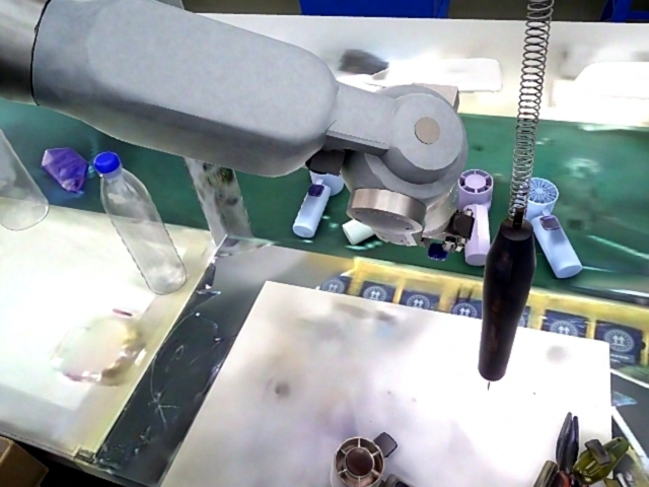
is the black tapered cylinder at pixel (509, 253) nearer to camera compared to the pliers at pixel (569, 449) Answer: yes
is the small water bottle at pixel (125, 208) nearer to camera compared to the fan at pixel (312, 206) Answer: yes
is the surface at (223, 106) nearer to camera compared to the surface at (438, 335) Answer: yes
is the surface at (534, 210) nearer to camera compared to the surface at (436, 6) Answer: yes
is the surface at (484, 141) nearer to camera compared to the surface at (548, 472) Answer: no
What depth would a depth sensor at the camera report for the surface at (188, 24)? Tell me briefly. Answer: 0.328 meters, roughly.
Roughly how far is the surface at (436, 6) from the small water bottle at pixel (125, 208) in the actual scene? Tell me briefly. Answer: Estimated: 1.723 meters.
